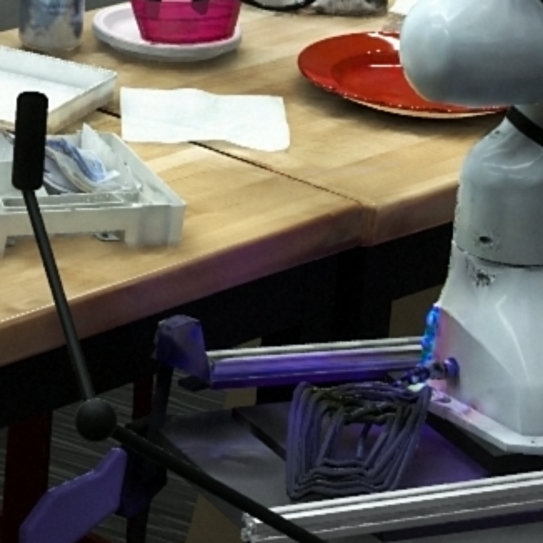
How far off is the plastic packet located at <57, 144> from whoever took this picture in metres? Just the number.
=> 3.97
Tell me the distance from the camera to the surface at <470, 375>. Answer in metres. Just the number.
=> 3.87
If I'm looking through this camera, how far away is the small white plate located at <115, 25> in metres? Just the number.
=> 4.52
